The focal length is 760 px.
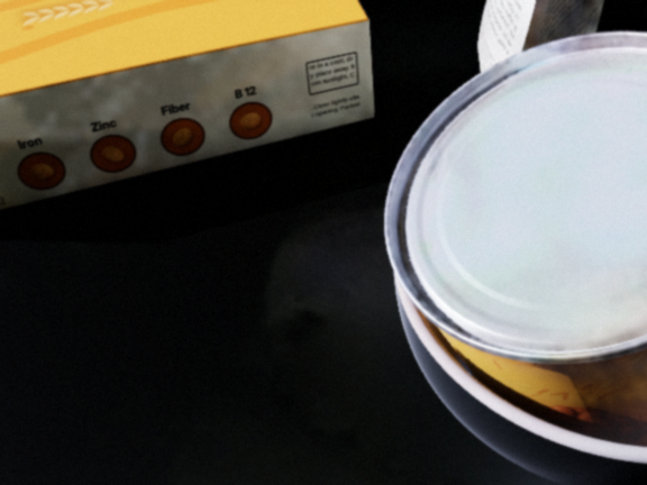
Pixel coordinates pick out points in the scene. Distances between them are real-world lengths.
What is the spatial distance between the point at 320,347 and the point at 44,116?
13.4 centimetres

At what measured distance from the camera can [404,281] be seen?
16.8cm

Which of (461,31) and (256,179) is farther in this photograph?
(461,31)

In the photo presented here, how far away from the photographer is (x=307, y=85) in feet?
0.999

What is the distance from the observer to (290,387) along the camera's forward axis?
24.4 cm

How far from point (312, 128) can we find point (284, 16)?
0.159ft

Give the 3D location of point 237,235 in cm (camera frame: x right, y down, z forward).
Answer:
(-3.2, -0.3, 29.0)

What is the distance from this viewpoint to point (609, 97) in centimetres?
17.3

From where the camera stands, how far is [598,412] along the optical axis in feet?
0.533

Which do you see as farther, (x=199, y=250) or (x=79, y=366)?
(x=199, y=250)

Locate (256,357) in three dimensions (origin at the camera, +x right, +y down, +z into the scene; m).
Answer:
(-0.022, 0.038, 0.253)

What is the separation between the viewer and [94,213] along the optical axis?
1.003 feet

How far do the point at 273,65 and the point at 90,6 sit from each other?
0.081 metres

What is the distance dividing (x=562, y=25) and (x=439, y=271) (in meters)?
0.131

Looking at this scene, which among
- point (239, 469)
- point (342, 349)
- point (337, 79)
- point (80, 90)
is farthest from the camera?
point (337, 79)

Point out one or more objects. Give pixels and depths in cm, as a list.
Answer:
- short can [636, 212]: 15.4 cm

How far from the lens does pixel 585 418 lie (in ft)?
0.547

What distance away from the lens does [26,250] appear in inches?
11.67
